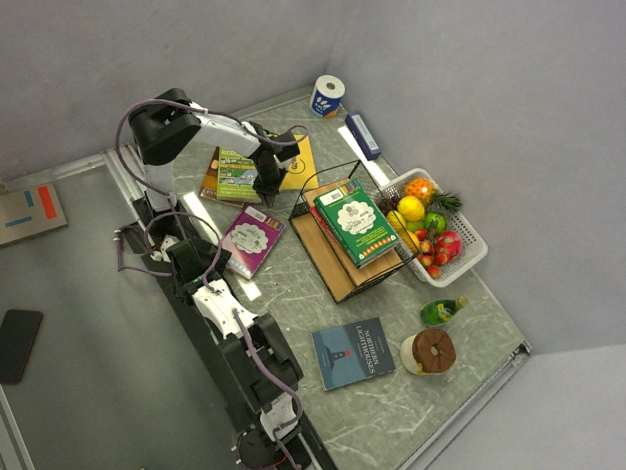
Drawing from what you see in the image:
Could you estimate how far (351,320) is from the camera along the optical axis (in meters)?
1.034

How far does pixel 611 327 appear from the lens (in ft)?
2.995

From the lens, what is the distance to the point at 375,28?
3.638 feet

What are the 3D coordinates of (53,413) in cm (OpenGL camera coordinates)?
(-56.3, -38.8, -78.5)

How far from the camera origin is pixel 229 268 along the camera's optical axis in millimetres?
997

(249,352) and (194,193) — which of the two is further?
(194,193)

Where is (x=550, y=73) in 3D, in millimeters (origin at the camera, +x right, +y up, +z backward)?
(512, 347, -780)

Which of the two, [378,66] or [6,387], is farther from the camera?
[378,66]

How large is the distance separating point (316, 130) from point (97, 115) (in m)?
0.678

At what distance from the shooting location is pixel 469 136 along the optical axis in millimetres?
1007

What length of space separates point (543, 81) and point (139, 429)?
118.4cm

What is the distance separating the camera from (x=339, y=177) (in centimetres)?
123.2

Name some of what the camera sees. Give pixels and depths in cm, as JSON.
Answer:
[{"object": "large yellow fruit", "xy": [418, 213], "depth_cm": 108.8}, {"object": "wire mesh shelf", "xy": [341, 278], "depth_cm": 106.4}, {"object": "paper roll", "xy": [324, 92], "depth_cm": 123.5}, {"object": "green book", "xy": [363, 236], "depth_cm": 89.4}, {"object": "flat beige box", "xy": [30, 214], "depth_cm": 92.5}, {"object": "blue book", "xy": [337, 349], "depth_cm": 97.3}]

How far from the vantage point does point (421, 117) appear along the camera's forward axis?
111.1 cm

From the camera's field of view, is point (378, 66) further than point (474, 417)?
Yes

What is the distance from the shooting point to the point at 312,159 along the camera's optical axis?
121.6 cm

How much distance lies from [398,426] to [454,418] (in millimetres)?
177

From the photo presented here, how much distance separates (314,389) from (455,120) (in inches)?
32.64
